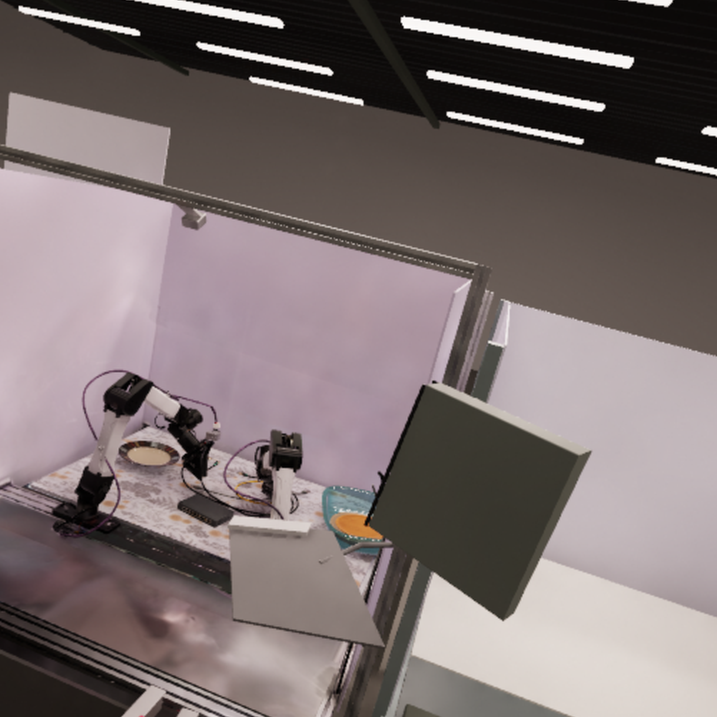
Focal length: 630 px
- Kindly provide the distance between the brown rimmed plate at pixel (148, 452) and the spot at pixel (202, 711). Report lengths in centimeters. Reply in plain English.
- A string stretched from the brown rimmed plate at pixel (148, 452) to the spot at pixel (202, 711) would measure 126 centimetres.
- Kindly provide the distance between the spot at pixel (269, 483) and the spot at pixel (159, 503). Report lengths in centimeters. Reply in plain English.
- A string stretched from the spot at pixel (269, 483) to the spot at pixel (159, 503) would measure 37 centimetres.
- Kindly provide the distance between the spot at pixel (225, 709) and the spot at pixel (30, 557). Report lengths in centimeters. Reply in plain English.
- A string stretched from the spot at pixel (225, 709) to the spot at pixel (30, 557) would measure 71 centimetres.
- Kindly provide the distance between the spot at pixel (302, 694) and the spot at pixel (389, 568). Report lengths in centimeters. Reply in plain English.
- A string stretched from the spot at pixel (302, 694) to the spot at pixel (389, 568) would measure 38 centimetres.
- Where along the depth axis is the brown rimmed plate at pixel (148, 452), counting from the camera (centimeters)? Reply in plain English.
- The brown rimmed plate at pixel (148, 452) has a depth from the camera of 236 centimetres.
